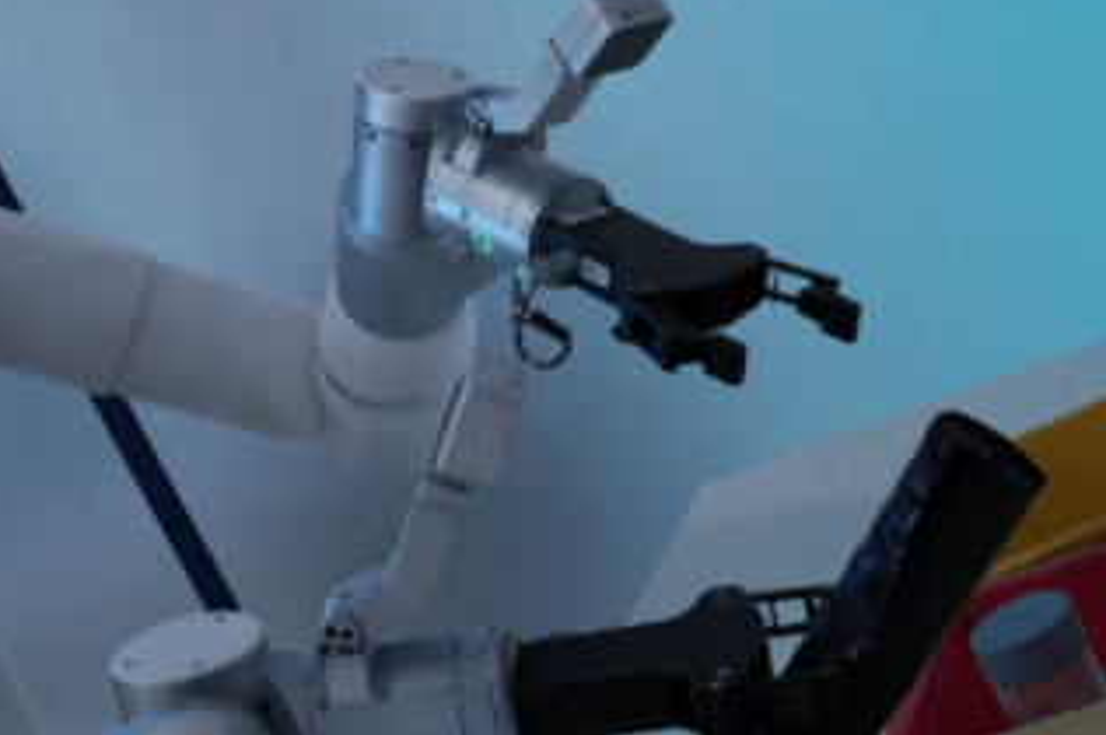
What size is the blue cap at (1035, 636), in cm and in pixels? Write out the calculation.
True size ~ 4.9 cm
Opposite edges: (980, 664), (1077, 616)
Size in pixels = sqrt((1077 - 980)**2 + (664 - 616)**2) = 108 px
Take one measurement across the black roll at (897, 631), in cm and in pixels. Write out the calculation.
True size ~ 4.6 cm
Opposite edges: (831, 591), (935, 654)
Size in pixels = sqrt((935 - 831)**2 + (654 - 591)**2) = 122 px
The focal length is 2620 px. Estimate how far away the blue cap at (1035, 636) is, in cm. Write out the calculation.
Distance from the camera = focal length * true size / size in pixels = 2620 * 4.9 / 108 = 118.9 cm
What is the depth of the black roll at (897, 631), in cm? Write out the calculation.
Distance from the camera = focal length * true size / size in pixels = 2620 * 4.6 / 122 = 98.8 cm
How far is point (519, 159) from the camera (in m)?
1.27
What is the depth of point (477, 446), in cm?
96.2
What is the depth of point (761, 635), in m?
1.01
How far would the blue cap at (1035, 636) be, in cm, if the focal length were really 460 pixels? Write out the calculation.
Distance from the camera = focal length * true size / size in pixels = 460 * 4.9 / 108 = 20.9 cm
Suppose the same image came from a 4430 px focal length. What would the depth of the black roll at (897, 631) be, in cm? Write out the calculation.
Distance from the camera = focal length * true size / size in pixels = 4430 * 4.6 / 122 = 167.0 cm
